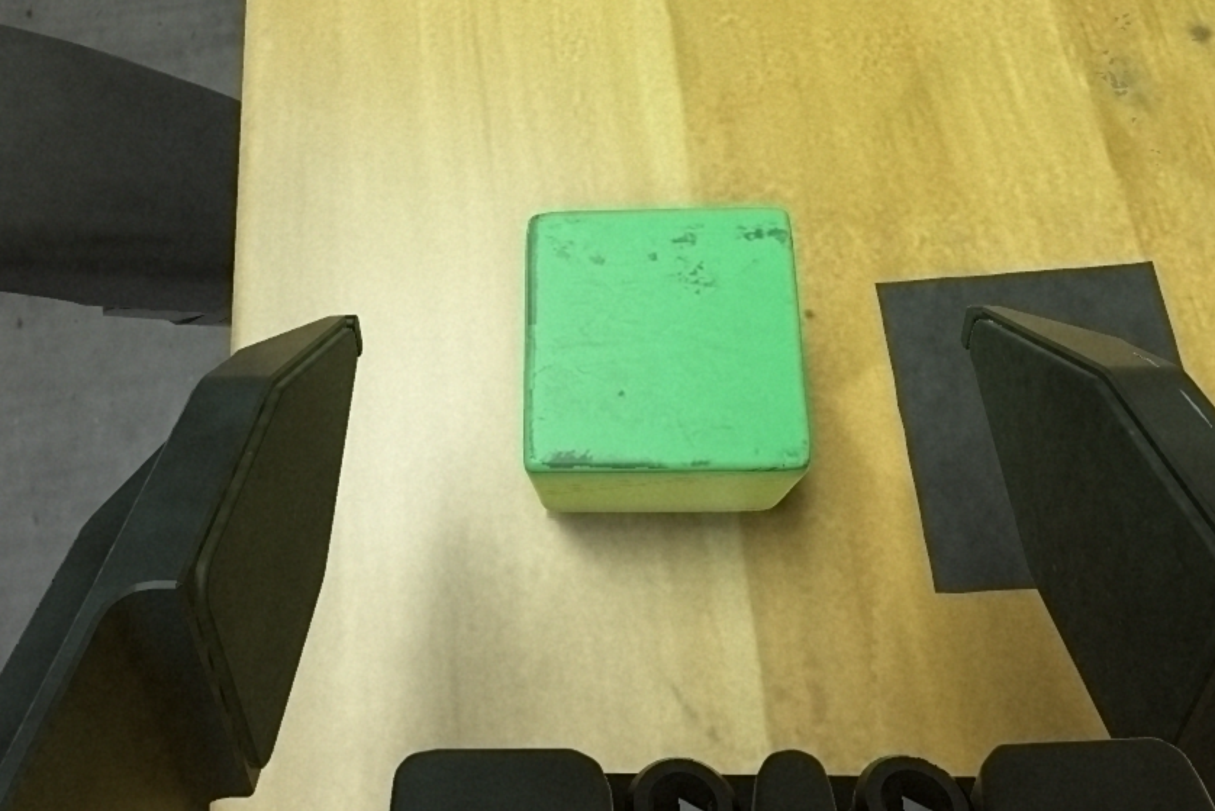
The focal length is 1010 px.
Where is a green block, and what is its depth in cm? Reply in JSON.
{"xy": [686, 408], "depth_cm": 14.1}
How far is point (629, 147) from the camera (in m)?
0.203
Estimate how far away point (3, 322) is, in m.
1.063
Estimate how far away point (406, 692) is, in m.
0.168
